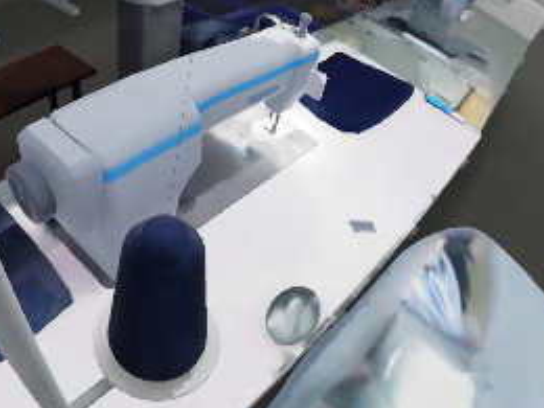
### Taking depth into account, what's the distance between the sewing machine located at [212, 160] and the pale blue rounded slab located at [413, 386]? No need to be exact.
Looks like 52 centimeters.

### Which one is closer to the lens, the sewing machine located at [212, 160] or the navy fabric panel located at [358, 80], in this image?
The sewing machine is nearer.

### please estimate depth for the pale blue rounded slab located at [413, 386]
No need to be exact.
The camera is 68 centimeters from the pale blue rounded slab located at [413, 386].

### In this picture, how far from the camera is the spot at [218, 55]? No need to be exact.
63 centimeters or so.

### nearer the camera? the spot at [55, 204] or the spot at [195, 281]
Closer: the spot at [195, 281]

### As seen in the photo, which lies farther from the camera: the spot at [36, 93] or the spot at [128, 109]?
Farther: the spot at [36, 93]

